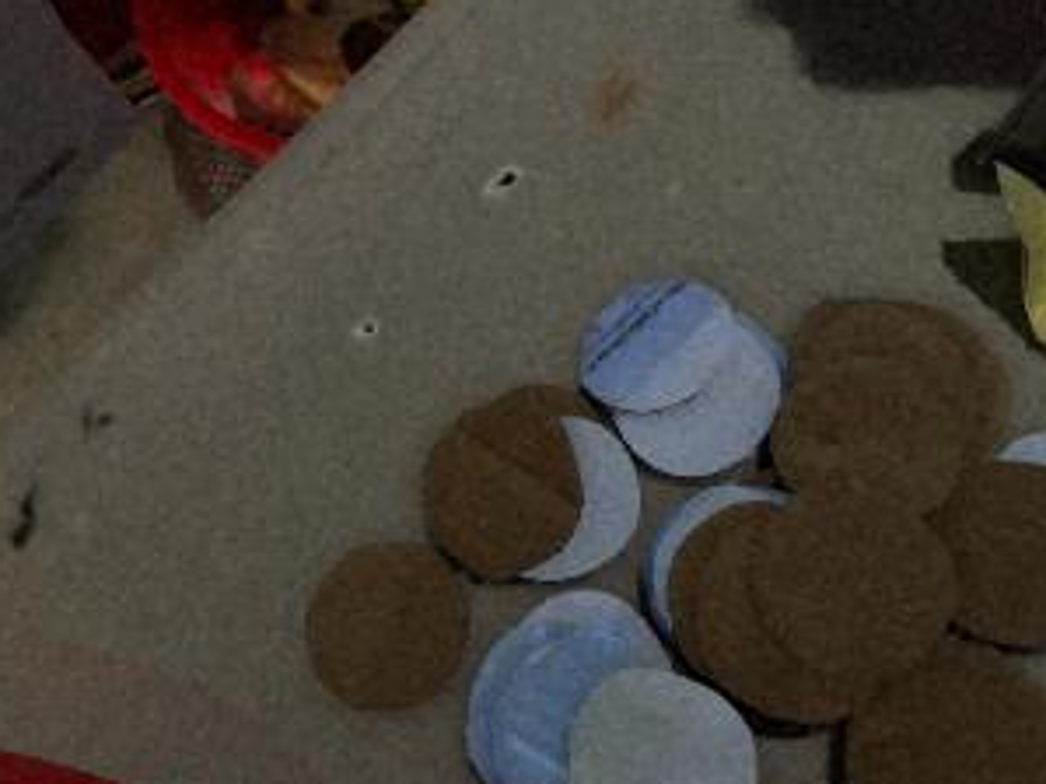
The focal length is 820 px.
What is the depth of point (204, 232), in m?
0.31
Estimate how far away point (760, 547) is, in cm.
23.3
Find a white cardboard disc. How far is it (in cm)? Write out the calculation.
Pixel: (641, 729)
Opposite edges: (566, 773), (754, 773)
Span in the image = 754 − 566 = 188 px
Actual span ≈ 5.0 cm
Depth = focal length × actual span / span in the image = 820 × 5.0 / 188 = 21.8 cm
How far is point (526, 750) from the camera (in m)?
0.23
